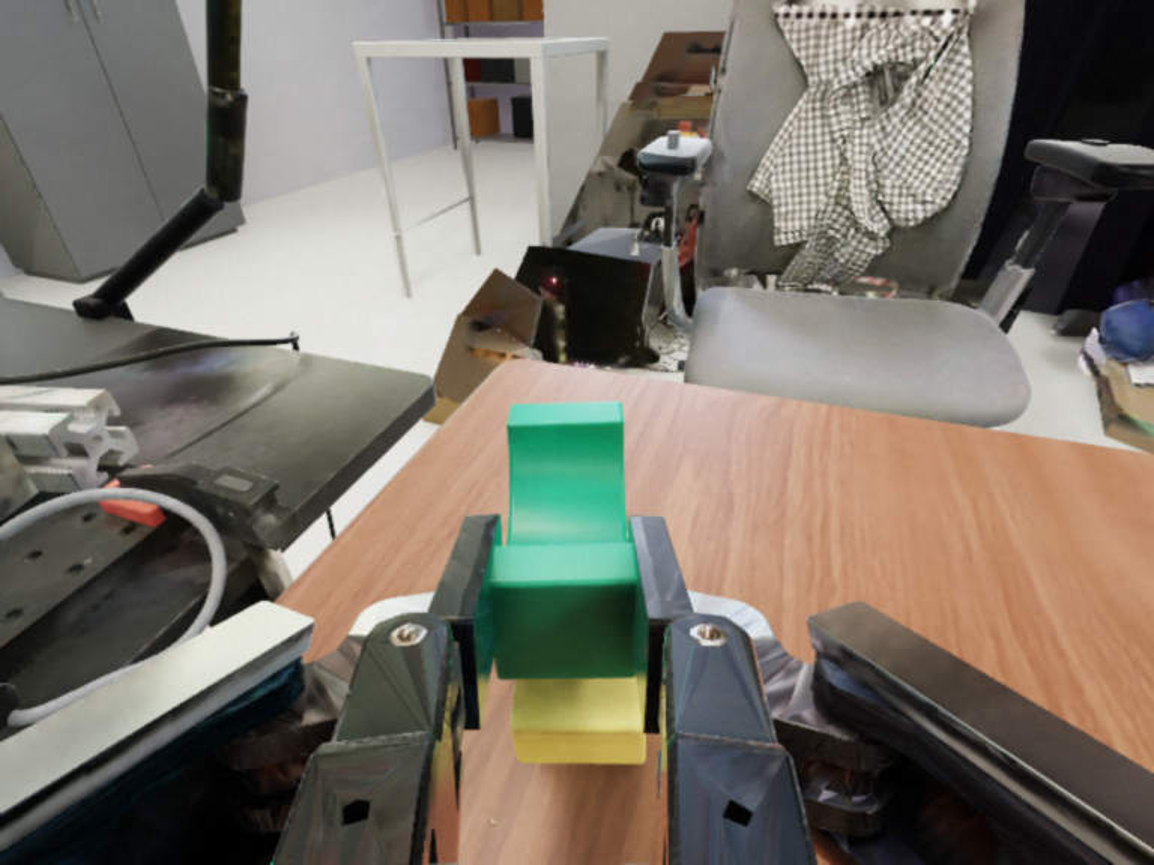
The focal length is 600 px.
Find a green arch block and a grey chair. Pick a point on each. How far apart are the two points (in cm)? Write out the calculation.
Green arch block: at (561, 457), depth ≈ 14.9 cm
Grey chair: at (800, 182), depth ≈ 105.5 cm
Difference in the image plane ≈ 60.1 cm
Depth difference = 105.5 - 14.9 = 90.6 cm
Total distance = sqrt(difference in the image plane^2 + depth difference^2) = sqrt(60.1^2 + 90.6^2) = 108.7 cm
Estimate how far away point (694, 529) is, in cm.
23.9
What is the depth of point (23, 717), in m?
0.202
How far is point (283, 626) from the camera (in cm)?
7.5
